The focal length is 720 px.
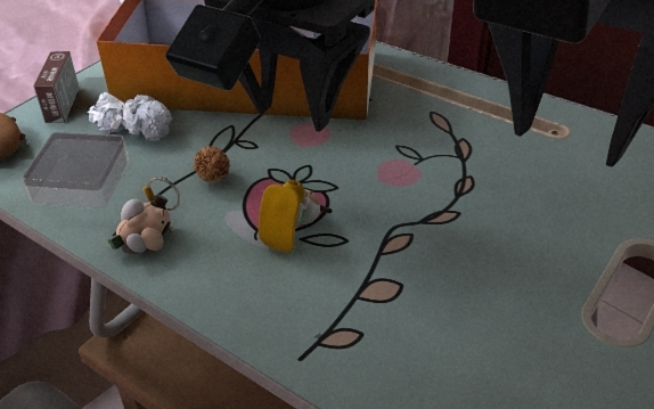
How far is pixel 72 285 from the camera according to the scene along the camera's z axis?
89.0 centimetres

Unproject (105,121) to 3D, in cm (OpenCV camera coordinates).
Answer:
(-19.7, -7.4, 62.8)

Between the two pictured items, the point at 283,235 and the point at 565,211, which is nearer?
the point at 283,235

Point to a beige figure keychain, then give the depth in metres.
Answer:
[138,231], 0.520 metres

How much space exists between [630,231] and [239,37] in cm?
32.6

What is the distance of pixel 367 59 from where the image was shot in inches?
24.16

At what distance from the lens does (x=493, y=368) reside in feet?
1.484

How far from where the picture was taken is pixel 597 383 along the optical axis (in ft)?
1.459

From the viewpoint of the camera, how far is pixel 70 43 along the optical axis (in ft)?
3.021

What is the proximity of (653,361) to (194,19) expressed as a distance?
35.0 centimetres

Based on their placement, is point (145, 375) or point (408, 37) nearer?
point (145, 375)

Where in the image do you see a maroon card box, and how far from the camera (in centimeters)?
[63, 79], 65.6 centimeters

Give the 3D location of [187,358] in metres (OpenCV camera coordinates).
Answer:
(-0.154, 0.170, 0.787)

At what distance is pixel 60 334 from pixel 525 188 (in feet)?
2.172

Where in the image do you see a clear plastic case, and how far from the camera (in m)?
(51, 180), 0.551 m

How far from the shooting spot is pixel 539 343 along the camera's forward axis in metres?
0.467

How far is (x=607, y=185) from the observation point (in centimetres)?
58.6

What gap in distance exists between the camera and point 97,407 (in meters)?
1.061

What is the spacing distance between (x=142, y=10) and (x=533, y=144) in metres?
0.414

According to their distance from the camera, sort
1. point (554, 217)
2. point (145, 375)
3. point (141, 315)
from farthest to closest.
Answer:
1. point (141, 315)
2. point (145, 375)
3. point (554, 217)
